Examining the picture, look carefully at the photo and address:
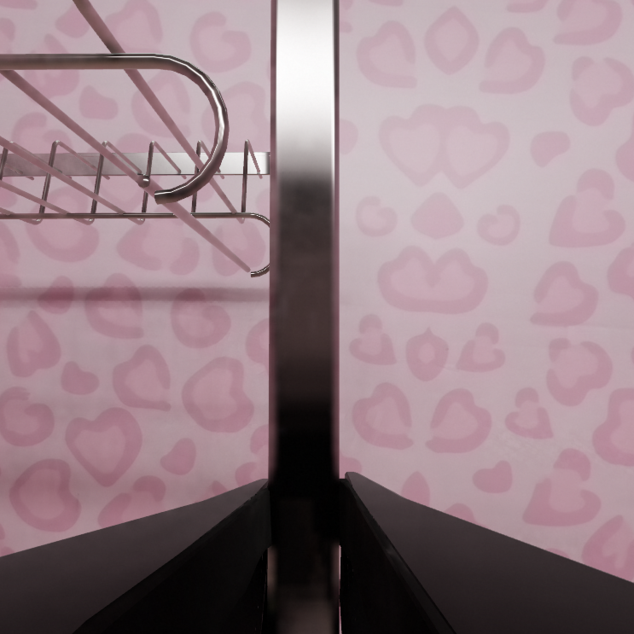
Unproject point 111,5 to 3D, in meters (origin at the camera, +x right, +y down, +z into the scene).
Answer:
(-0.197, -0.298, 0.397)

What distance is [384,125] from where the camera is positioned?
0.396m

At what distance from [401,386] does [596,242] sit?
0.227 meters

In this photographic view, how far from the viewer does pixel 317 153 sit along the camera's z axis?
6.8 cm

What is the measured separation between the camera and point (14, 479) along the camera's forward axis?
40.5 cm

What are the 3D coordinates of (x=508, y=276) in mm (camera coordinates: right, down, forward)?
(181, -38, 394)

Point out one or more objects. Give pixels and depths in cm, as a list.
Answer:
- silver dish rack (302, 384): 6.7 cm

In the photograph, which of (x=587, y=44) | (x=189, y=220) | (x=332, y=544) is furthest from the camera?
(x=587, y=44)

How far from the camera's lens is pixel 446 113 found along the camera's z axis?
395mm

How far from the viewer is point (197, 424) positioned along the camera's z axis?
1.315 feet

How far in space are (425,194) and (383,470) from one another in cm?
26.6

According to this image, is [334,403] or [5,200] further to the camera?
[5,200]

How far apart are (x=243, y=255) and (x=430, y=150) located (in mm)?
204

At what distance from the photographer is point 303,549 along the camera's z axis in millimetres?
66

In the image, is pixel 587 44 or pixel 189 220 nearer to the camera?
pixel 189 220

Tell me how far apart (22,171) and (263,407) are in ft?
0.860

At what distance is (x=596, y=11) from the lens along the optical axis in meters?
0.390

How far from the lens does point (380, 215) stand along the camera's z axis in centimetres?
39.7
